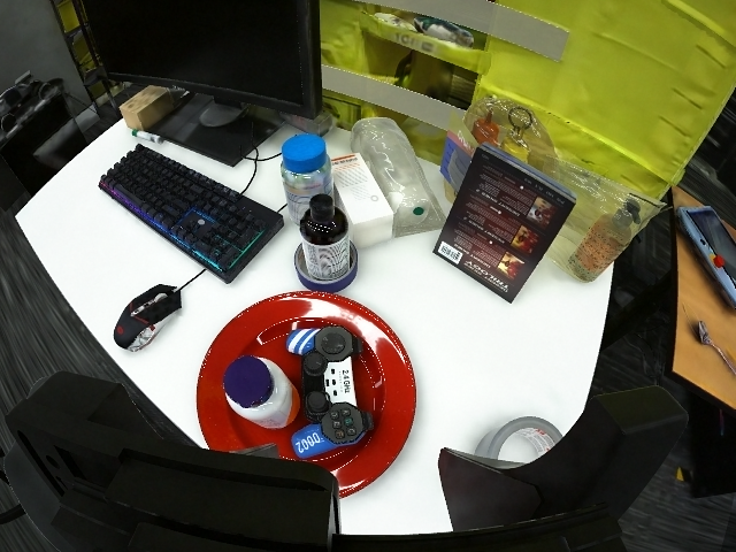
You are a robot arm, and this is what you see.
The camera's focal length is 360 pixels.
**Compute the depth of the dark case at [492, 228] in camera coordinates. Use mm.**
~440mm

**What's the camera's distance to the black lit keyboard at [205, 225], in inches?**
~20.2in

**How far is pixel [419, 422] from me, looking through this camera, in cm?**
~38.9cm

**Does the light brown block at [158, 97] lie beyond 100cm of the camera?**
no

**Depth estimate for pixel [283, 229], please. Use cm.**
~53.5cm

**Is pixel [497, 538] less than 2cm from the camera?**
no

